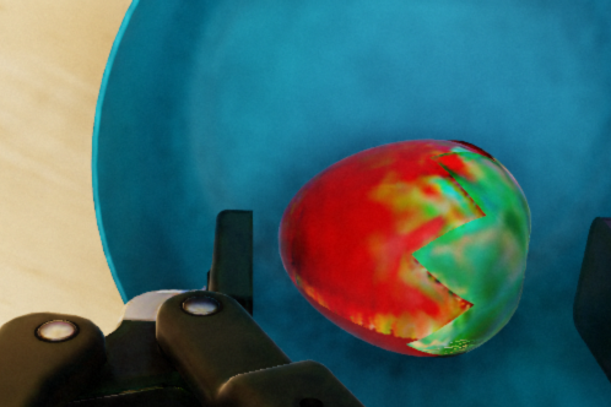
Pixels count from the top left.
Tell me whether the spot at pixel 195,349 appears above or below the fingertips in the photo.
Below.
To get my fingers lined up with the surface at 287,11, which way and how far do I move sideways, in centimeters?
Left 2.3 centimeters.
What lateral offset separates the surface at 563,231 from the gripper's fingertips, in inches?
Right 1.5 inches.
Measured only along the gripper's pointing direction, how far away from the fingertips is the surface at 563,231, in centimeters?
3.1 centimeters.
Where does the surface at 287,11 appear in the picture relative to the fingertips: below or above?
Above.
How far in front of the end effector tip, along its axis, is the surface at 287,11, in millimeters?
33 millimeters.
